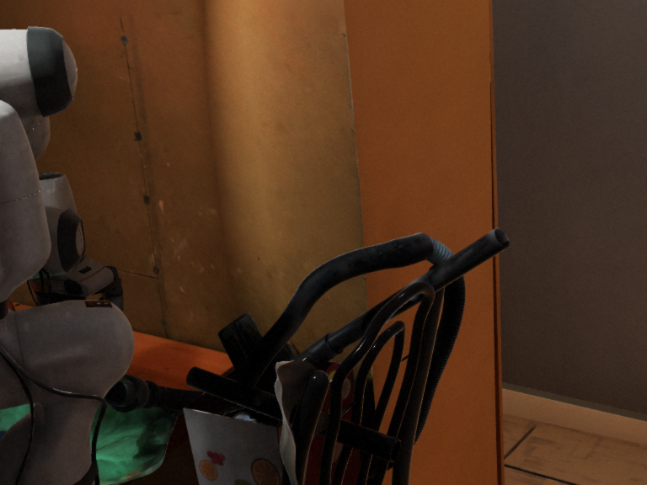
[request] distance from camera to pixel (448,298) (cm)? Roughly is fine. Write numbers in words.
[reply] One hundred eighty-three centimetres.
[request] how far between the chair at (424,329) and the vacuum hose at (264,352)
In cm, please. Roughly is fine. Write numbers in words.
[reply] Twenty-six centimetres.
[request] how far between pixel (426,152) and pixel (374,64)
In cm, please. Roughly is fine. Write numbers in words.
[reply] Twenty-five centimetres.
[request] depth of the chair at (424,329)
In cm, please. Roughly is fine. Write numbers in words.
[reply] One hundred eighty-one centimetres.
